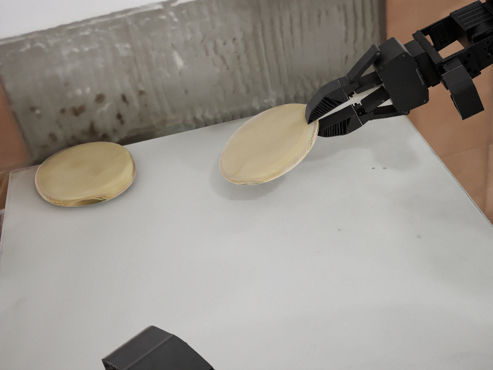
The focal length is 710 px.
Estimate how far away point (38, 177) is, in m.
1.040
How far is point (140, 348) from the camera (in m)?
0.317
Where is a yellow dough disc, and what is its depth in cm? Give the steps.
Position in the image: (288, 143)
Opposite edges: (223, 175), (306, 120)
Size in pixels = √((306 − 223)² + (175 − 120)²) = 100 px
True size ≈ 13.2 cm
Distance = focal length × true size / size in pixels = 710 × 13.2 / 100 = 93.7 cm
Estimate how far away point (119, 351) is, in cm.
32.2
